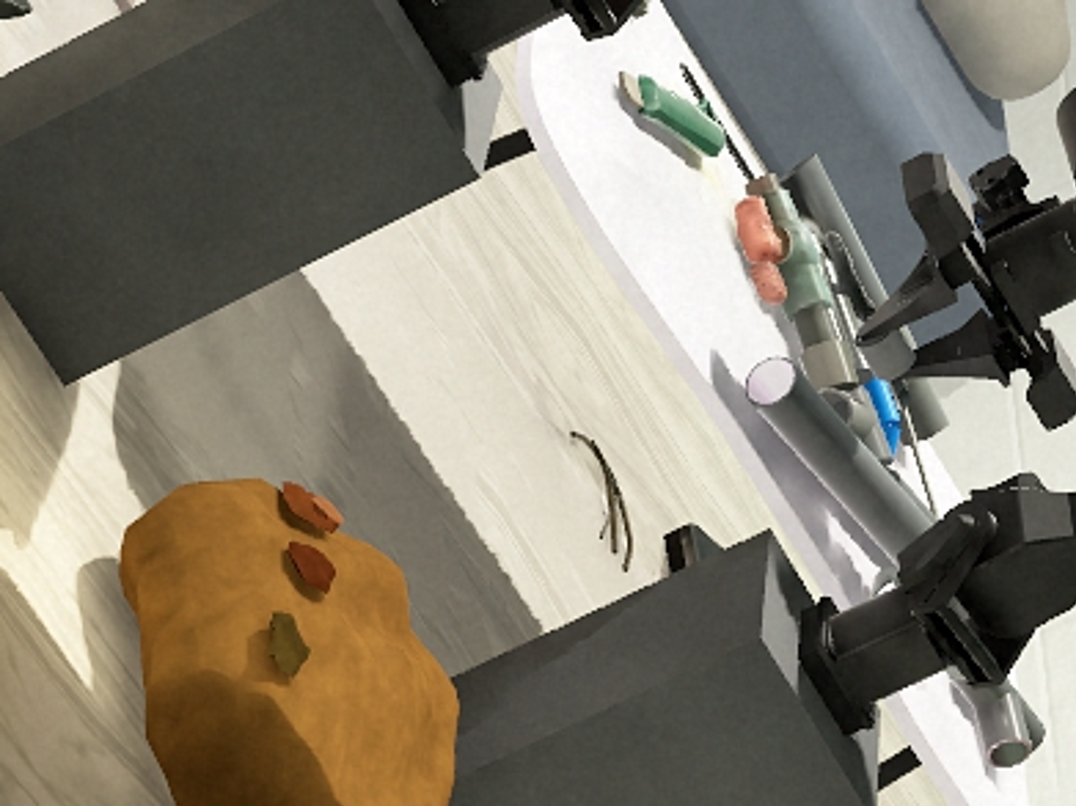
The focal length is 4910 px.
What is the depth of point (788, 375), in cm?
302.3
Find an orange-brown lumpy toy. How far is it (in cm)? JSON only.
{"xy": [304, 752], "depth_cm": 262.7}
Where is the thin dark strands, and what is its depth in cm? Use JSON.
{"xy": [612, 499], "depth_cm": 364.9}
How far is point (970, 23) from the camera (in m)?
4.831
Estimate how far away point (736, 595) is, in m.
2.873
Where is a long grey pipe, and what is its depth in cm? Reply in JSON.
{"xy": [796, 408], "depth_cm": 300.0}
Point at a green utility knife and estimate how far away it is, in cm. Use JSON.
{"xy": [697, 130], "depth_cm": 310.8}
